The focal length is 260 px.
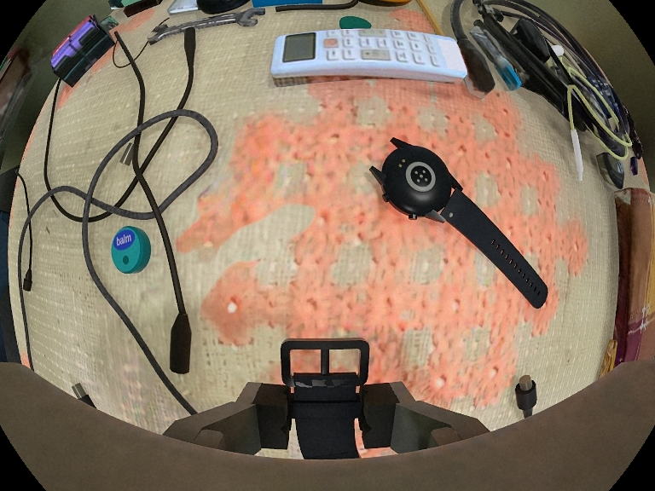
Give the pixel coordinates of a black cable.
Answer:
[183,356]

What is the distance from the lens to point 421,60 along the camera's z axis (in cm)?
14.0

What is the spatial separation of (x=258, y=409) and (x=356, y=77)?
19.2 cm

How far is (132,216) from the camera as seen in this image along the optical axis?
13.9 cm

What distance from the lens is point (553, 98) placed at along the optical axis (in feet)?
0.465

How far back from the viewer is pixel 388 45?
14.1cm

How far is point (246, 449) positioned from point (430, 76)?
0.229 metres

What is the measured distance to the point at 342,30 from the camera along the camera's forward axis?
0.142 meters

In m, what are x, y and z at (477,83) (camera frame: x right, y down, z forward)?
(0.112, -0.122, 0.144)

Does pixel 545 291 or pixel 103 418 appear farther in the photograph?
pixel 545 291

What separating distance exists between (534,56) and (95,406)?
1.619 feet

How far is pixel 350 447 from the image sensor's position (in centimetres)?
7.5

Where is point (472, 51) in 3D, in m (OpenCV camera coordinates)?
(0.120, -0.160, 0.146)

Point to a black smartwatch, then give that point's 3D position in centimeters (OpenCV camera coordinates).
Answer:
[420,169], at (5.4, -4.5, 14.0)

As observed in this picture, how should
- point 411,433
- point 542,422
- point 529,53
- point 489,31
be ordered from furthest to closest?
1. point 489,31
2. point 529,53
3. point 411,433
4. point 542,422

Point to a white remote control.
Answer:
[315,55]

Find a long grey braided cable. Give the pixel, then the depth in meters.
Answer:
[143, 346], 0.135 meters

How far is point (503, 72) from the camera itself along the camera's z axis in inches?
6.04

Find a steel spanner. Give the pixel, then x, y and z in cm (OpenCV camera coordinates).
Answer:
(243, 18), at (-7.3, -19.9, 15.4)

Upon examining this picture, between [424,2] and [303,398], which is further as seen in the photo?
[424,2]

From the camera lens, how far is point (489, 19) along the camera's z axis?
0.136 meters

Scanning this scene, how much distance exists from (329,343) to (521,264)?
0.514ft
